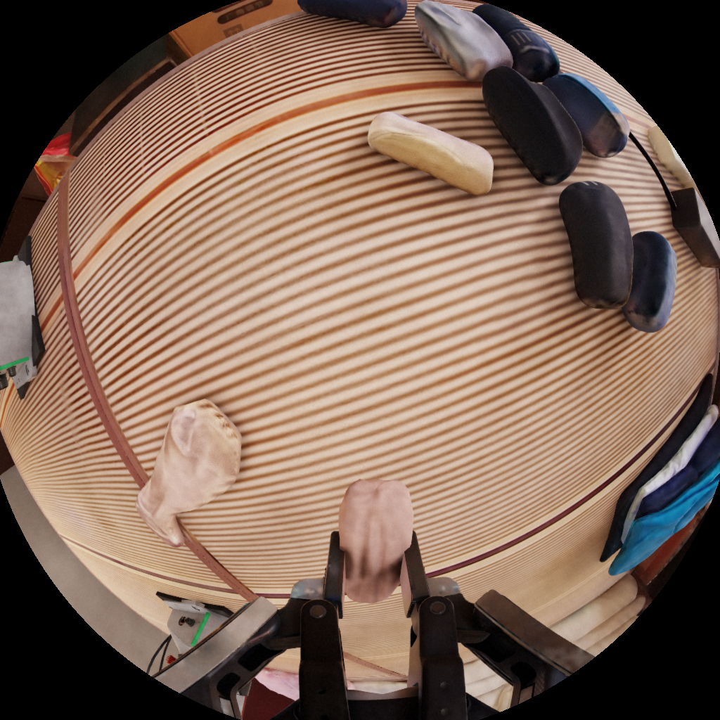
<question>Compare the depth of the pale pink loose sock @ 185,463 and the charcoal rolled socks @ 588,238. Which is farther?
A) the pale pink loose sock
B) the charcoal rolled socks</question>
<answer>A)</answer>
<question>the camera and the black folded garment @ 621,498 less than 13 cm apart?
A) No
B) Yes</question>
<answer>A)</answer>
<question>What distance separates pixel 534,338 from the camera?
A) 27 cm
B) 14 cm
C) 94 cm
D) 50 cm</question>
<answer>B)</answer>
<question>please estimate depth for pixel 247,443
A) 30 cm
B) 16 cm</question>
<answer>B)</answer>
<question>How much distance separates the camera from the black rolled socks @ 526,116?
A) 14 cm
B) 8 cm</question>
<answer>B)</answer>
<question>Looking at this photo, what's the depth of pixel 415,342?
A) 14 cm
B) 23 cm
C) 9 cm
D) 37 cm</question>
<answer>A)</answer>
